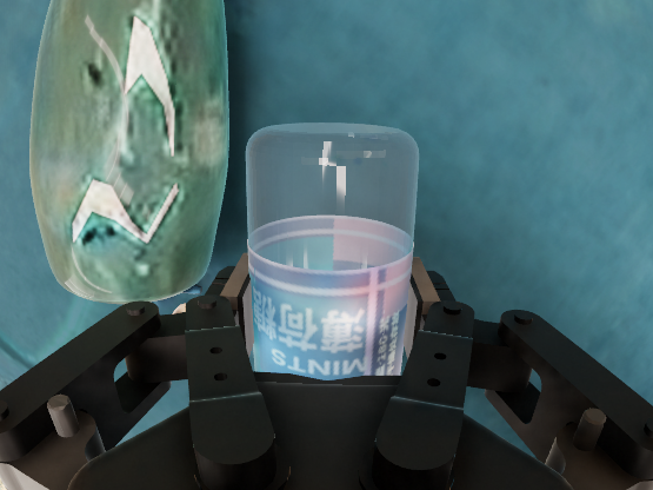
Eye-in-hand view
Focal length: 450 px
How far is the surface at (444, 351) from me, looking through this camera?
8.6 cm

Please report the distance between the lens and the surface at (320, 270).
11.4 cm

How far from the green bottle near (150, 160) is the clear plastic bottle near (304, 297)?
8.0 cm

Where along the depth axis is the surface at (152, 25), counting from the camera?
13.9 cm

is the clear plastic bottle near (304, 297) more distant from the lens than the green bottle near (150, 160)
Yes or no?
no

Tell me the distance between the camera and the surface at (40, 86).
14.6 cm

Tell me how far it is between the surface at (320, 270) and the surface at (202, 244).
8.8 cm

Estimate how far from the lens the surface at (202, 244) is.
18.6 cm

